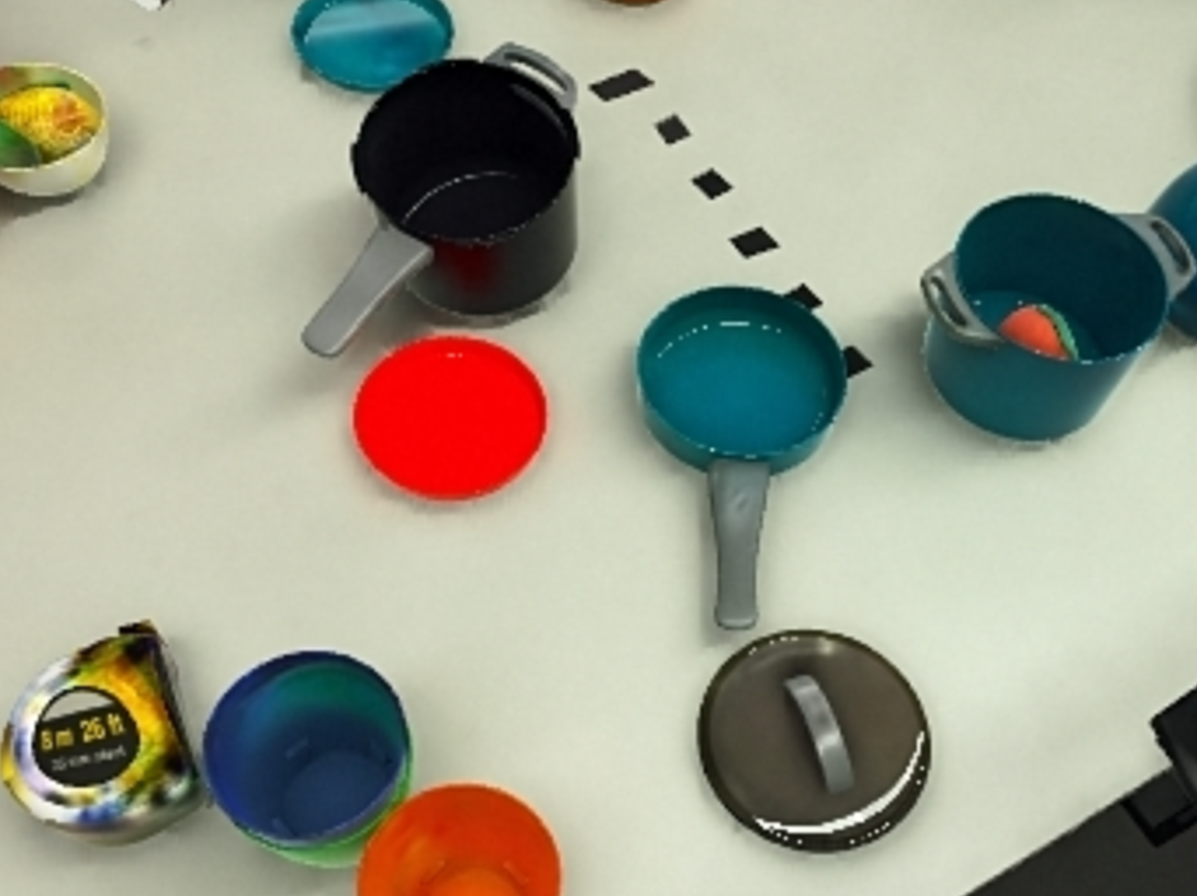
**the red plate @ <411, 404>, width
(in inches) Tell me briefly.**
Width-wise, the red plate @ <411, 404> comes in at 3.9 inches.

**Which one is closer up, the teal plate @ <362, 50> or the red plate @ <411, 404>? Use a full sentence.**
Of the teal plate @ <362, 50> and the red plate @ <411, 404>, the one in front from the camera's view is the red plate.

